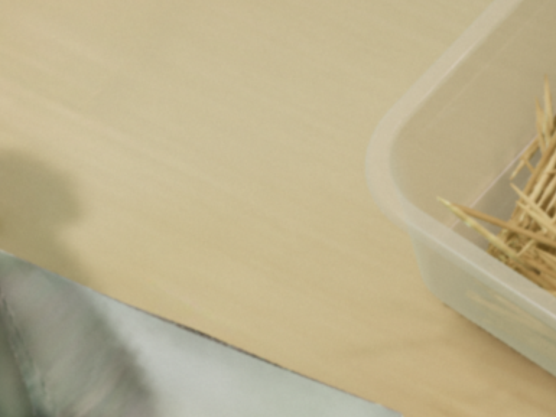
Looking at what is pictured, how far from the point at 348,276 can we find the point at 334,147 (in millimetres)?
43

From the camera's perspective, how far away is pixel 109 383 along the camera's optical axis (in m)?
0.76

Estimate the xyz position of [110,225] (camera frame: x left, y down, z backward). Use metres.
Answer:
(0.047, 0.005, -0.817)

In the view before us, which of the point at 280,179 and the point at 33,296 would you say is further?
the point at 280,179

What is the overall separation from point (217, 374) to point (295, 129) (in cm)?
11.8

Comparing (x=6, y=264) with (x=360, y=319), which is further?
(x=360, y=319)

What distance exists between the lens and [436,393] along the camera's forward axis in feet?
2.54

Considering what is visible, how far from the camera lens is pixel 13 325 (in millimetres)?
758

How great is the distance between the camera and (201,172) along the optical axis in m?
0.82

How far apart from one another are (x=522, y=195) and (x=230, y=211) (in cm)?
9.2

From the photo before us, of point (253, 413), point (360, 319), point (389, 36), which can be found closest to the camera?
point (253, 413)

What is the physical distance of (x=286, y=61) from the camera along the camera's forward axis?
0.84 m

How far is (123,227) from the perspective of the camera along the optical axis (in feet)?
2.68

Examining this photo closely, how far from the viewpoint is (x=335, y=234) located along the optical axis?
80.6 cm

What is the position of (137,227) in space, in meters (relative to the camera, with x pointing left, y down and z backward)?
(0.039, 0.005, -0.815)

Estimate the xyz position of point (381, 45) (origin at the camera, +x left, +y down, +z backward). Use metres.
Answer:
(-0.030, -0.047, -0.840)

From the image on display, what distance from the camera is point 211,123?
83.2 centimetres

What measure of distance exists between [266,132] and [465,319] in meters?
0.09

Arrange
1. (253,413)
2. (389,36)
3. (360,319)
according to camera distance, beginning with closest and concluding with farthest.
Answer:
1. (253,413)
2. (360,319)
3. (389,36)

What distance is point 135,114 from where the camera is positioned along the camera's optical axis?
0.84m

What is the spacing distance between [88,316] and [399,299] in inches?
3.82

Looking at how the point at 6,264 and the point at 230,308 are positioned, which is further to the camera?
the point at 230,308

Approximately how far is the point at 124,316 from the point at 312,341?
0.246 ft
